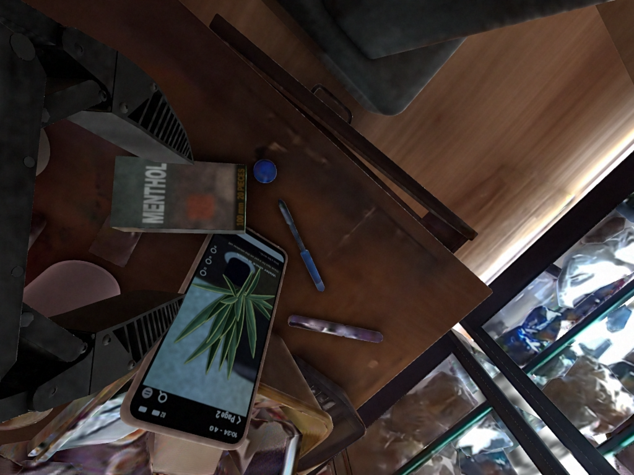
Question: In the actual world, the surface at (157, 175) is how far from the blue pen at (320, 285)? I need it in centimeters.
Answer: Around 19 cm

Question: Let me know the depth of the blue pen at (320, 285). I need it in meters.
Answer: Around 0.33 m

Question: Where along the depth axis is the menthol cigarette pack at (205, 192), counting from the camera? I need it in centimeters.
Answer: Around 23 cm

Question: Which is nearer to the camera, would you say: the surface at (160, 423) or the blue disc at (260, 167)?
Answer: The surface at (160, 423)

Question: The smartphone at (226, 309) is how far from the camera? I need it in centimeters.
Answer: Around 23 cm

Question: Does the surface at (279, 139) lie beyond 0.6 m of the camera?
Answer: No

